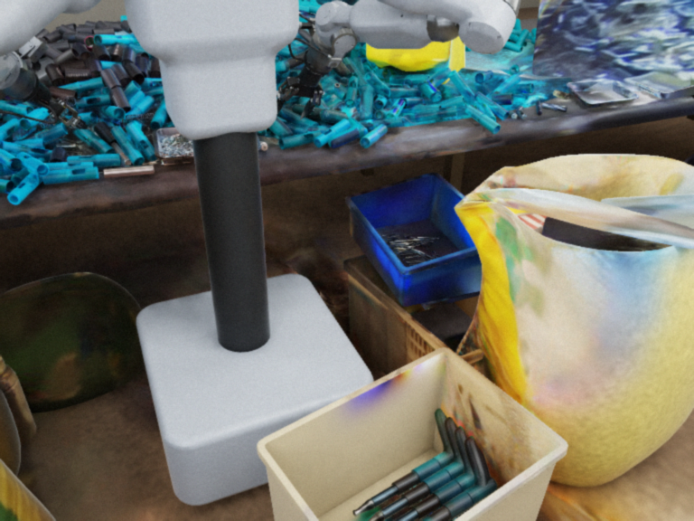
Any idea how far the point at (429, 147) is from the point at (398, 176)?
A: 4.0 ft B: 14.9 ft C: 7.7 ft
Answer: A
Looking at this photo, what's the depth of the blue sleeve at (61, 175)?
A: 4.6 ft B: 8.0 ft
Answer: A
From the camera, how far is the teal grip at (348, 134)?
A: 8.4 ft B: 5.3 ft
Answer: B
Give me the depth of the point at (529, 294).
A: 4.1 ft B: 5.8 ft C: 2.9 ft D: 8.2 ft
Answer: A
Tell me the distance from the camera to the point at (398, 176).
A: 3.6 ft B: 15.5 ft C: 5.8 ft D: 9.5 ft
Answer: D
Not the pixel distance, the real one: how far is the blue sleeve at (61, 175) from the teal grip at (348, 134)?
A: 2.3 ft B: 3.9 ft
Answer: A
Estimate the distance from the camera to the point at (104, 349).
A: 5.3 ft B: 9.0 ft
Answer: A
